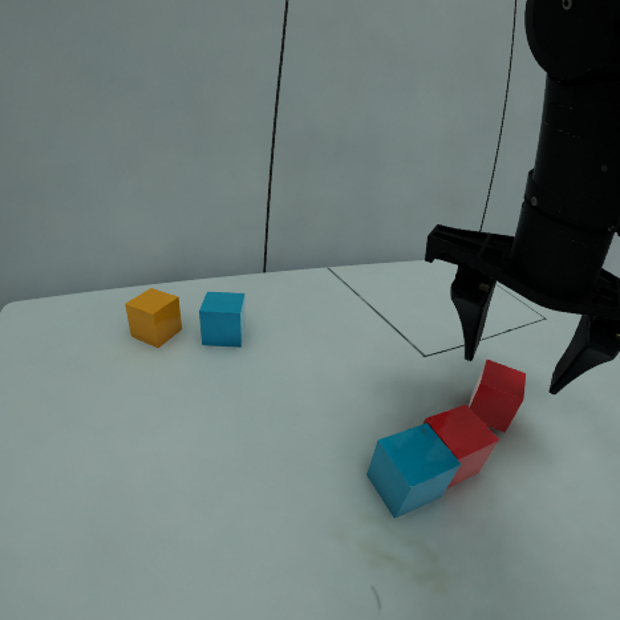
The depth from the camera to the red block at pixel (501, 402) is 26.3cm.
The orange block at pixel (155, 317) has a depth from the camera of 32.3cm.
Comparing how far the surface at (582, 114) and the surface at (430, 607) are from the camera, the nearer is the surface at (582, 114).
